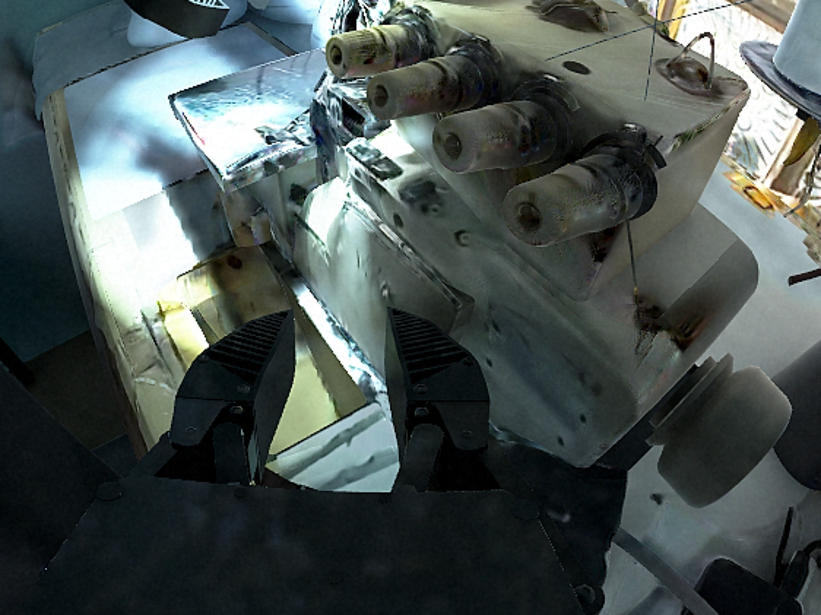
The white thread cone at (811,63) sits 353mm from the gripper's fingertips.
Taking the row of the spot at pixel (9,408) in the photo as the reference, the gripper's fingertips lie above it.
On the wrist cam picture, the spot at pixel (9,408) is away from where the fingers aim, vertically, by 112mm down.
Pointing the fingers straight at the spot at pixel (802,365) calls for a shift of 259mm to the right and 35mm down.
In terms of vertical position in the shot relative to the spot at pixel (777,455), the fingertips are further up.
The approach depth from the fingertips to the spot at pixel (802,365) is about 18mm.
